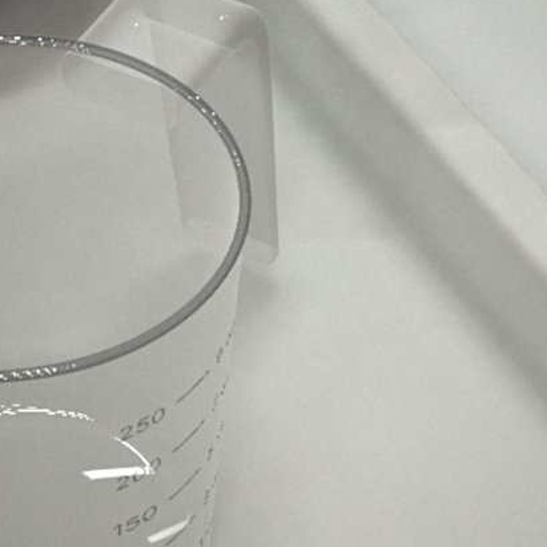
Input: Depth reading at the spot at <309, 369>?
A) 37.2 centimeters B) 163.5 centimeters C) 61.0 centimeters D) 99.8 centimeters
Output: C)
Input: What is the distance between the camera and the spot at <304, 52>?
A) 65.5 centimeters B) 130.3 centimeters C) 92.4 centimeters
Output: A)
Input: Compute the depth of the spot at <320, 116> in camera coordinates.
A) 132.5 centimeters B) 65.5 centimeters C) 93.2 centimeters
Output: B)
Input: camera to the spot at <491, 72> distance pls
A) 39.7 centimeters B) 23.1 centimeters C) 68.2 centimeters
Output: C)
